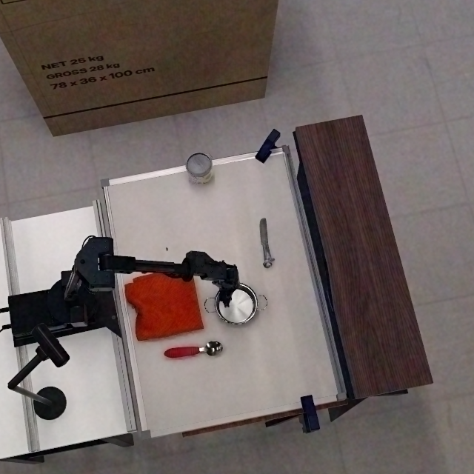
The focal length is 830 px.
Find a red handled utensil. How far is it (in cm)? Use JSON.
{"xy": [214, 348], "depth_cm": 191.4}
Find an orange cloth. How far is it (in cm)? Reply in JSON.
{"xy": [176, 313], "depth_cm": 193.1}
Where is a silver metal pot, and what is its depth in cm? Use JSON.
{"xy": [240, 312], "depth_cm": 193.7}
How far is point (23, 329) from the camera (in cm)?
186.8
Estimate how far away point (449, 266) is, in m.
2.719
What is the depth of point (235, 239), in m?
1.990
